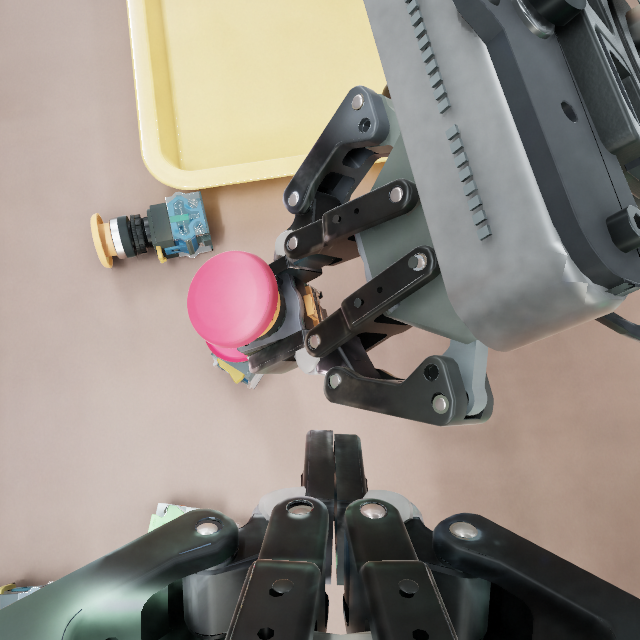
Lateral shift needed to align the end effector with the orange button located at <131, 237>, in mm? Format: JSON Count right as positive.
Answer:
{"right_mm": -135}
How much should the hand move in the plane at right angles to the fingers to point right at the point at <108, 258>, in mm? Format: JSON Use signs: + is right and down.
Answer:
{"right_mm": -158, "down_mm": -17}
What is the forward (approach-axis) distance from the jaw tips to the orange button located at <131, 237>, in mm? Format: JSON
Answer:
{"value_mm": 264}
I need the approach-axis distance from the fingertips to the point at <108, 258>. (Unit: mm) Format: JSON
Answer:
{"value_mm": 280}
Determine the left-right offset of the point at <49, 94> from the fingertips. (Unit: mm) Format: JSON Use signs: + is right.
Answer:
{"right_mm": -221}
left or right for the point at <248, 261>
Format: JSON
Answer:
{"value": "left"}
